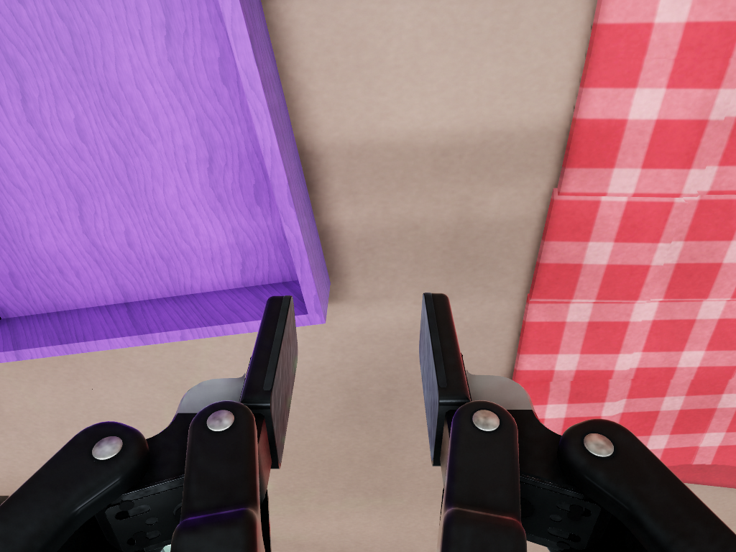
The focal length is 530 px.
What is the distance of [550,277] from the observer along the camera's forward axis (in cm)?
31.3

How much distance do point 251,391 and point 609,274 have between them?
265 mm

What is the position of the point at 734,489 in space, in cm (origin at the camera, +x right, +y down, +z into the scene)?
(30.0, 17.4, 43.4)

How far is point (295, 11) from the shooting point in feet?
0.787

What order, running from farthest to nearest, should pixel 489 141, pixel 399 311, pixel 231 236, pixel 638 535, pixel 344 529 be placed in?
1. pixel 344 529
2. pixel 399 311
3. pixel 231 236
4. pixel 489 141
5. pixel 638 535

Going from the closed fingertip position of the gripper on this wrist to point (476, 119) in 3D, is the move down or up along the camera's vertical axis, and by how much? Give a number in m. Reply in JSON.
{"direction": "up", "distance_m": 0.091}

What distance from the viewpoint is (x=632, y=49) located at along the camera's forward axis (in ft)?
0.797

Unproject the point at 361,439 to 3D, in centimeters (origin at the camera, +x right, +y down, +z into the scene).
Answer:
(-0.5, 12.5, 40.4)

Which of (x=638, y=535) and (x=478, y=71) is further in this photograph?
(x=478, y=71)

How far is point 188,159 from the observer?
0.903 ft

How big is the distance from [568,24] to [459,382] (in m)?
0.205

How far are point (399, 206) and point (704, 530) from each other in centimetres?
23.1

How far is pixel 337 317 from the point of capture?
1.110 ft

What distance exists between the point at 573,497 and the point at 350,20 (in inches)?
8.69

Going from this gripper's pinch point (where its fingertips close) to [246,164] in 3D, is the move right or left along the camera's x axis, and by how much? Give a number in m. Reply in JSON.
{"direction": "left", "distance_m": 0.061}

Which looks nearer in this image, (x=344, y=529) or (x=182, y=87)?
(x=182, y=87)

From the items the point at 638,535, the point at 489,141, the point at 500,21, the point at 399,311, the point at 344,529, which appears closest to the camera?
the point at 638,535

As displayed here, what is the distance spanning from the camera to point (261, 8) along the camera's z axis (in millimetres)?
237

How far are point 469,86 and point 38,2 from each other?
19.9 cm

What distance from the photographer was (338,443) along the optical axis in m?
0.407

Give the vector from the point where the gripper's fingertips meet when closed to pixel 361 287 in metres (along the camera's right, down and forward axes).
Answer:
(-0.001, -0.005, 0.184)

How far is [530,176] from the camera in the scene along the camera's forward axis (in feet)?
0.929

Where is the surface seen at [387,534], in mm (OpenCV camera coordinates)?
(18, 232, 477)

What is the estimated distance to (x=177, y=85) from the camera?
254 millimetres

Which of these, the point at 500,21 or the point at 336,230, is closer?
the point at 500,21

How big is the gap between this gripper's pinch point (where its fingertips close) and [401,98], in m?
0.157

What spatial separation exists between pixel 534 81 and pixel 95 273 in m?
0.267
